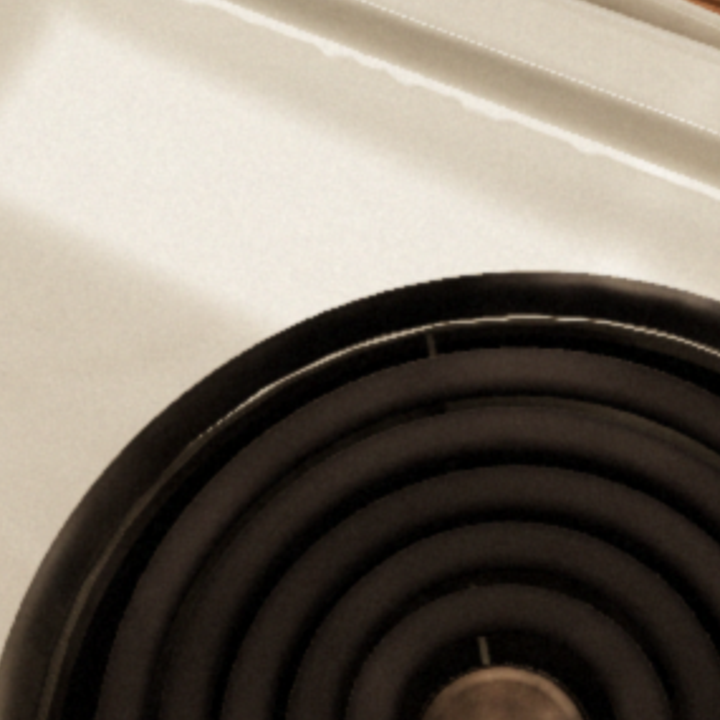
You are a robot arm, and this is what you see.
How far into the scene is the spot at column 592, row 549, counting from the camera, in millimeters?

329mm.

I'd like the distance from the camera to the spot at column 577, row 339. Measure in millimeters.

357mm.

Which of the spot at column 655, row 102 and the spot at column 456, row 713 is at the front, depth-wise?

The spot at column 456, row 713.

What is the distance between the camera and the spot at column 291, row 405, in millimeters?

359mm.

The spot at column 683, row 486 vs the spot at column 370, row 162: is the first one nearer the camera?

Yep.

How much distance lies between the spot at column 456, row 713 and the spot at column 592, row 549, point to point, in millimeters?

37mm.

